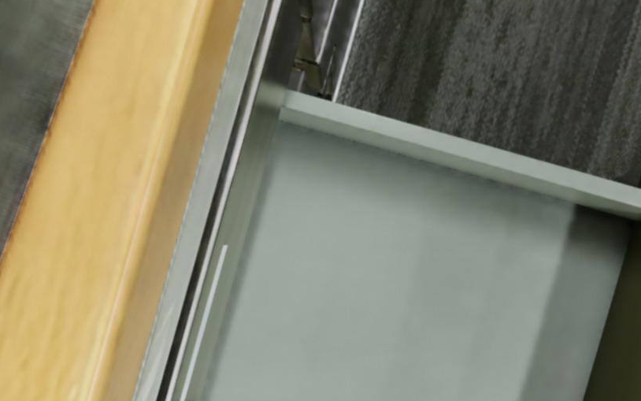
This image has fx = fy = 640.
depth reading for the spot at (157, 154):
6 inches
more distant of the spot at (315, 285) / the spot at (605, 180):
the spot at (315, 285)
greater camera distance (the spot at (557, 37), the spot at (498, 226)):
the spot at (557, 37)
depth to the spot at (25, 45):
6 inches
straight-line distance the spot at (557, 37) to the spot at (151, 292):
43 inches
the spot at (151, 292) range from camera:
7 inches
